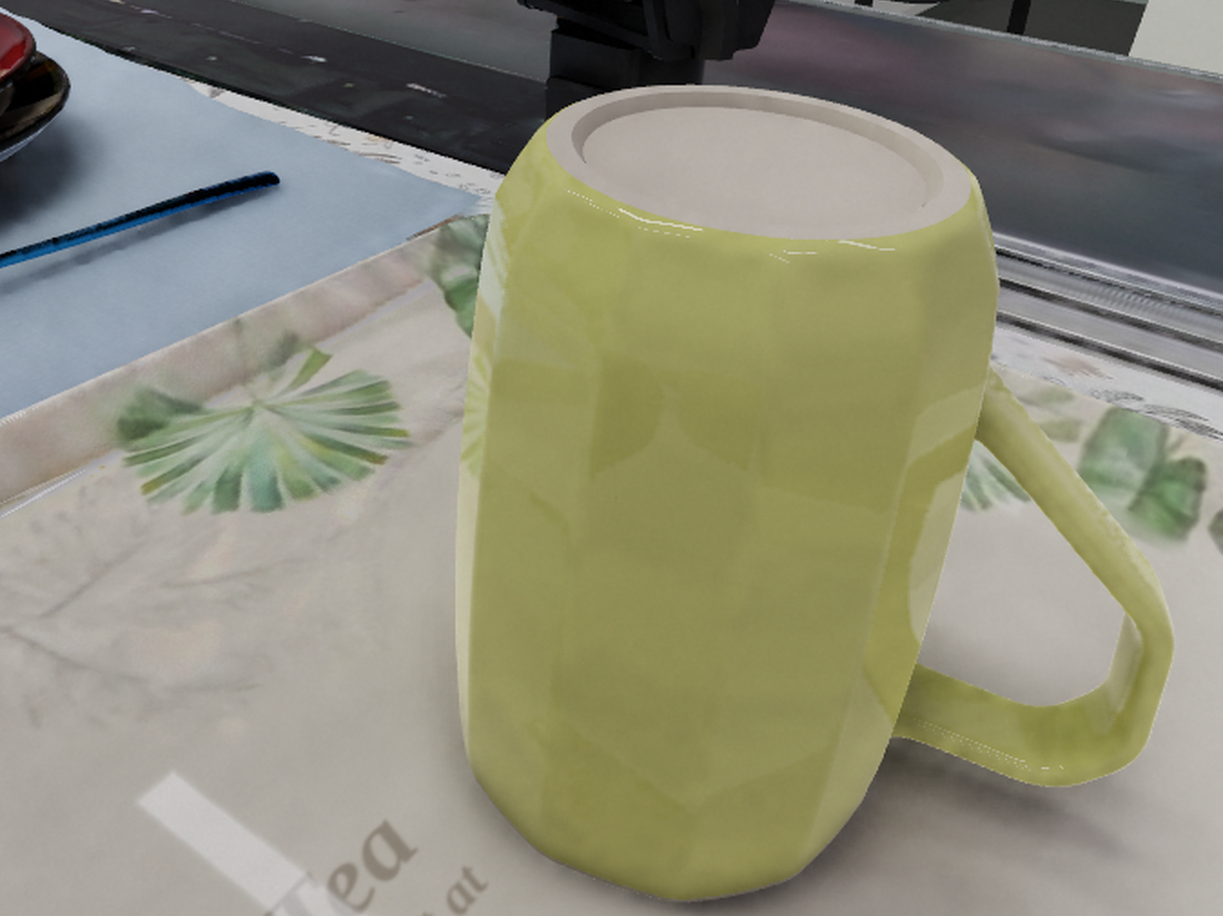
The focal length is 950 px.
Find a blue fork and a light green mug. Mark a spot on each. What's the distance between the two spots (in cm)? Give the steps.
Blue fork: pixel (0, 260), depth ≈ 30.9 cm
Light green mug: pixel (739, 543), depth ≈ 11.7 cm
Difference in the image plane ≈ 21.5 cm
Depth difference = 30.9 - 11.7 = 19.2 cm
Total distance = √(difference in the image plane² + depth difference²) = √(21.5² + 19.2²) = 28.8 cm
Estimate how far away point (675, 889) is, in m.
0.152
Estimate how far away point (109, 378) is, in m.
0.242
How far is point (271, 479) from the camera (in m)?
0.236
